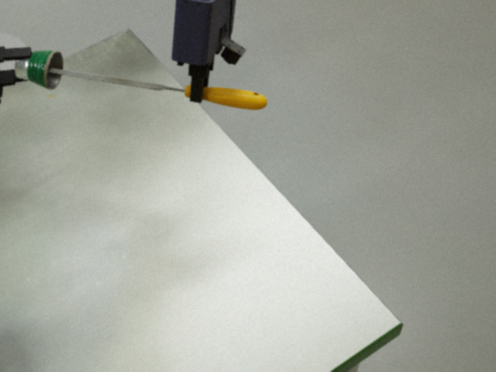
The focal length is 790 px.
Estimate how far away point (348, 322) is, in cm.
106.4
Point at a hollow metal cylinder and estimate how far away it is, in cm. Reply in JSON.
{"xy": [42, 76], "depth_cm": 112.2}
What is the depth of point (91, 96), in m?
1.35
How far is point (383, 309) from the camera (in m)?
1.07
